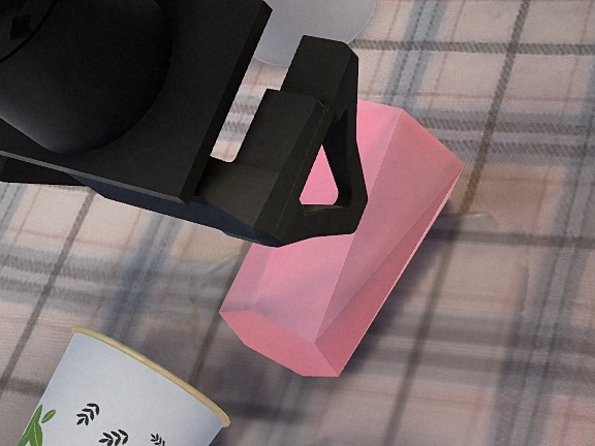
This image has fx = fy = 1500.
(1) Give me the depth of the spot at pixel <333, 9>.
A. 12.9 inches
B. 6.0 inches
C. 27.7 inches
D. 59.8 inches
Solution: C
(2) The spot at pixel <229, 231> from the spot at pixel <451, 170>, distance?
A. 3.3 inches
B. 6.8 inches
C. 1.6 inches
Solution: B
(3) farther from camera: the spot at pixel <359, 236> or the spot at pixel <229, 231>?
A. the spot at pixel <359, 236>
B. the spot at pixel <229, 231>
Solution: A
(4) Find the distance between the spot at pixel <380, 181> and the camera.
A. 23.1 inches
B. 39.6 inches
Solution: A
(5) At what distance from the camera does the spot at pixel <451, 170> appear?
A. 23.8 inches
B. 77.7 inches
C. 43.0 inches
D. 13.2 inches
Solution: A
(6) The spot at pixel <75, 170> is it farther from camera than the spot at pixel <349, 333>?
A. No
B. Yes
Solution: A
